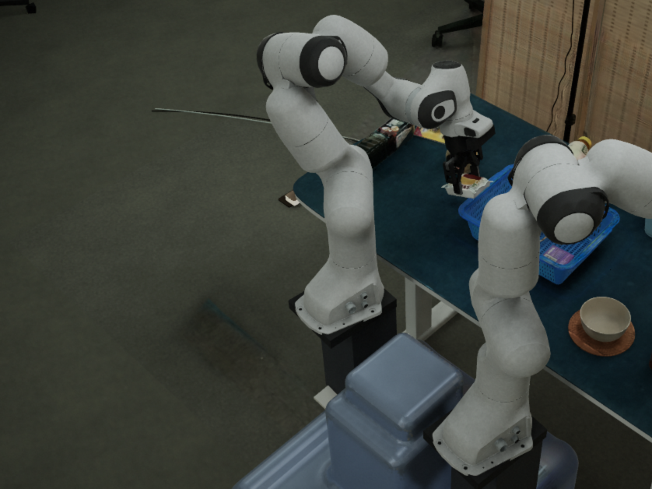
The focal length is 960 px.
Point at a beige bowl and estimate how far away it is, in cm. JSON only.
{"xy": [601, 315], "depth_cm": 229.7}
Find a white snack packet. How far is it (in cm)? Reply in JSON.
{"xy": [474, 182], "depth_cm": 241.4}
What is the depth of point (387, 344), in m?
2.248
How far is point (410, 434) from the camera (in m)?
2.108
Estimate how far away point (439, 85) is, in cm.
224.0
